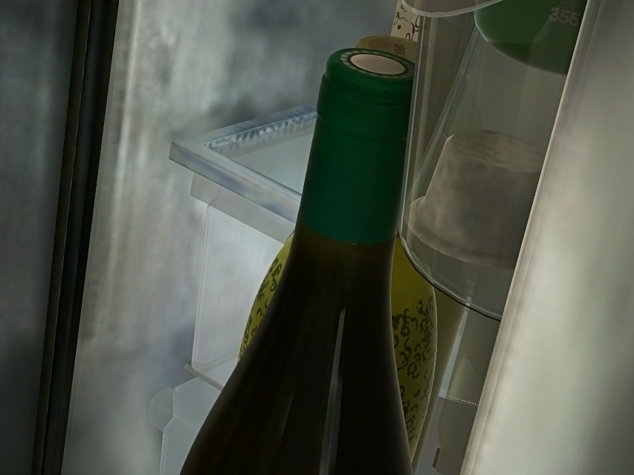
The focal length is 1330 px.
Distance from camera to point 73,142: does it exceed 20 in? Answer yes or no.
yes

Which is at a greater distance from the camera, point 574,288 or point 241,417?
point 241,417

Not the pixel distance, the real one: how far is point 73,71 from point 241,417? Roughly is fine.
~28 in

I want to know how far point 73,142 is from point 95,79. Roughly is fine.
~2 in

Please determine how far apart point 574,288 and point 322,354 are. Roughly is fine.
~4 in

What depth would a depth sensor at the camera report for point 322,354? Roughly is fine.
~15 in

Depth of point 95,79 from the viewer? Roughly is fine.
~41 in

